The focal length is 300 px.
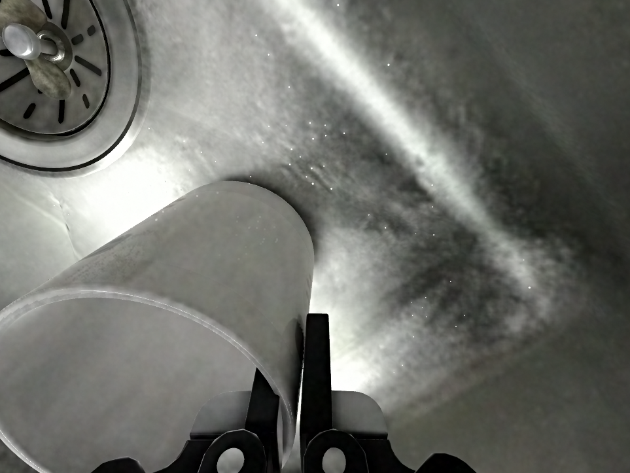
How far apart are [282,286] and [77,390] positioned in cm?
7.7

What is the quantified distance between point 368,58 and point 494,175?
0.238 feet

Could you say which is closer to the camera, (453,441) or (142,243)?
(142,243)

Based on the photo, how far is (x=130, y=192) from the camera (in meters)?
0.158

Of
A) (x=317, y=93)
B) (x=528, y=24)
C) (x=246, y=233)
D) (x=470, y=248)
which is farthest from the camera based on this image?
(x=470, y=248)

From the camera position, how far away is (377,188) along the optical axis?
146 millimetres

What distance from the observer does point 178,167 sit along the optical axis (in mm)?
151

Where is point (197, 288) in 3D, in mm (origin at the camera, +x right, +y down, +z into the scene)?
(-26, 12, 67)

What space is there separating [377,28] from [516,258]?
0.404 feet

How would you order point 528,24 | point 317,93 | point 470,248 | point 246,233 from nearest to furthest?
point 528,24
point 246,233
point 317,93
point 470,248

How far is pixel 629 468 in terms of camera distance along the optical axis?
95 mm

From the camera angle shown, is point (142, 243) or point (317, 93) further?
point (317, 93)

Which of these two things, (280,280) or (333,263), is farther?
(333,263)

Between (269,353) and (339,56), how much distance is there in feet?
0.379

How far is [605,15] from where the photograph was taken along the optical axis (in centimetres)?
5.3

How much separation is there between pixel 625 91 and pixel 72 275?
0.124 m

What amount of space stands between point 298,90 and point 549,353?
0.162 m

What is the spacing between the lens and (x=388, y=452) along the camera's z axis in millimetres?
61

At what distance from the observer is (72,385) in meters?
0.098

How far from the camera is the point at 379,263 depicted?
16.1cm

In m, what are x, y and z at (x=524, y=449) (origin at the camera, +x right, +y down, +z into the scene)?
(0.082, 0.084, 0.118)

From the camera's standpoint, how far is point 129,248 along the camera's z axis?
0.076m

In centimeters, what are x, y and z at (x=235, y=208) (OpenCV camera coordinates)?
(-3.0, -1.1, 11.2)
